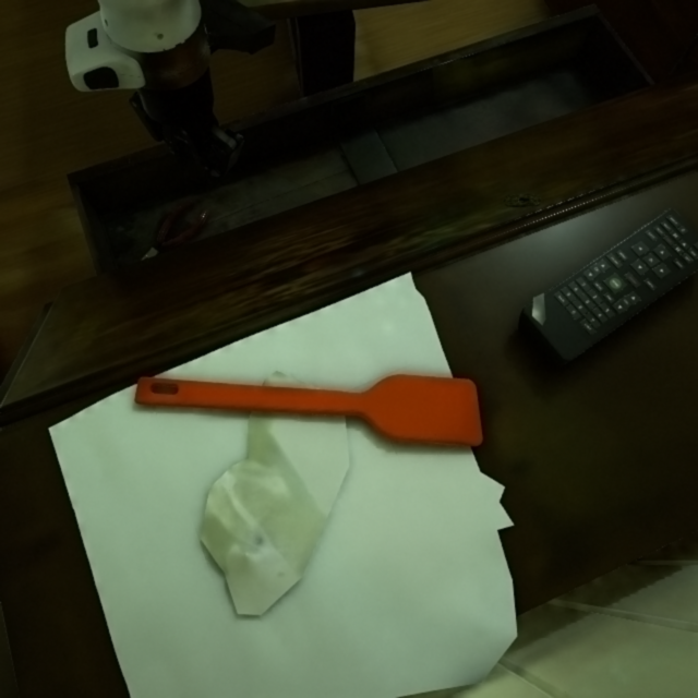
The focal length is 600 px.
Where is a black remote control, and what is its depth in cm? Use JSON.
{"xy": [581, 300], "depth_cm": 46.2}
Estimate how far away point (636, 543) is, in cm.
42.8
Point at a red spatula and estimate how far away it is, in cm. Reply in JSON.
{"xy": [445, 416], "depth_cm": 44.7}
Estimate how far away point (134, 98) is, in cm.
66.2
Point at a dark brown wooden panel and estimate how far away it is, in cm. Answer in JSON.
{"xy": [356, 221], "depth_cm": 65.3}
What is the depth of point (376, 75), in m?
0.936
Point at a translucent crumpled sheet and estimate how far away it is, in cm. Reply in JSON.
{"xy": [283, 476], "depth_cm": 43.6}
